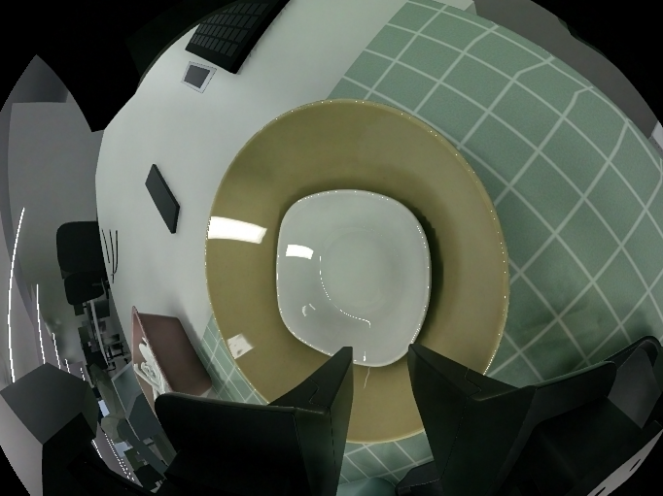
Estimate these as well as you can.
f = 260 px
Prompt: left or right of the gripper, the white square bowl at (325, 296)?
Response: Left.

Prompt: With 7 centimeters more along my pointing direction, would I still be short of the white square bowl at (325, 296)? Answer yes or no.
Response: yes

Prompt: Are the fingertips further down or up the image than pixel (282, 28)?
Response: The fingertips are further down in the image.

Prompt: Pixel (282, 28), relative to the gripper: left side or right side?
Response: Left, judging by the image.

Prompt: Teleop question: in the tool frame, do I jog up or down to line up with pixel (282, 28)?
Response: You'd move up.

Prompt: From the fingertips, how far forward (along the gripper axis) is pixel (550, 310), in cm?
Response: Estimated 4.6 centimeters.

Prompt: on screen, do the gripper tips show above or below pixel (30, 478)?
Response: In the photo, the gripper tips are above pixel (30, 478).

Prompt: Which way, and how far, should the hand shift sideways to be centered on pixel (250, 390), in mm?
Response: 160 millimeters left or so.

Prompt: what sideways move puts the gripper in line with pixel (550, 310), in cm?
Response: From here, 13.5 centimeters right.

